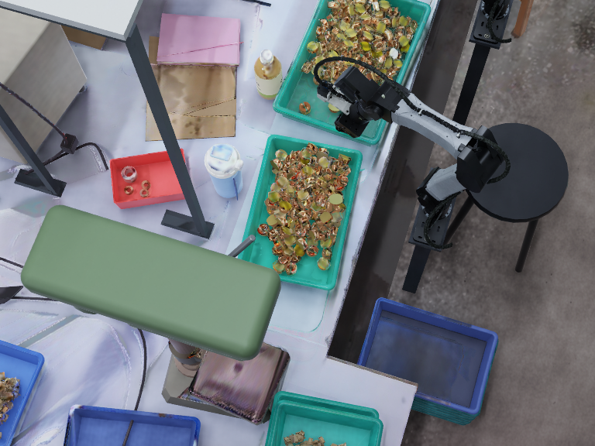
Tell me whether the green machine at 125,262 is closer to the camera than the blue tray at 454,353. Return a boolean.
True
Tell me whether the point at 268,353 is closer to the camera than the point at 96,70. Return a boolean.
True
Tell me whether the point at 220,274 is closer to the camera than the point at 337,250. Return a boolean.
True
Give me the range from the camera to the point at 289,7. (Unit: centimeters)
~263 centimetres
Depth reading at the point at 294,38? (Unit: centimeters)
~260 centimetres
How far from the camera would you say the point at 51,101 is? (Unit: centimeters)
~242 centimetres
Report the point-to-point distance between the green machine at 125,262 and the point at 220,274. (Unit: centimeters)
~16 centimetres
